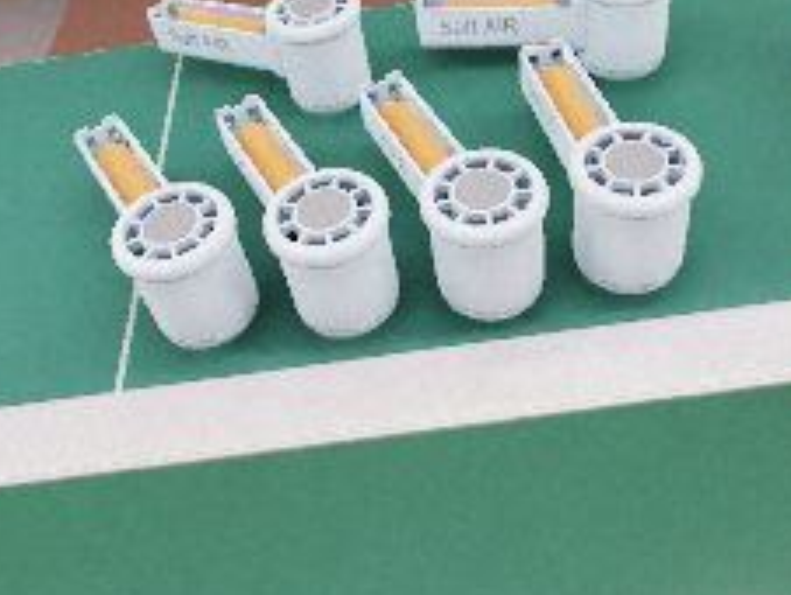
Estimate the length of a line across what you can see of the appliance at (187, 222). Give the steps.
Actual span ~ 5.4 cm
Edges: (112, 248), (230, 208)
Apparent span = sqrt((230 - 112)**2 + (248 - 208)**2) = 125 px
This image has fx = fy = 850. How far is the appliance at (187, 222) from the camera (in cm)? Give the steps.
Distance from the camera = focal length * actual span / apparent span = 850 * 5.4 / 125 = 36.7 cm
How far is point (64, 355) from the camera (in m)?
0.420
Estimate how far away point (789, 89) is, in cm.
48.6
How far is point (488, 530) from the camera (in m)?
0.332
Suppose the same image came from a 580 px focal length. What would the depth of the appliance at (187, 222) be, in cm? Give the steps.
Distance from the camera = focal length * actual span / apparent span = 580 * 5.4 / 125 = 25.1 cm
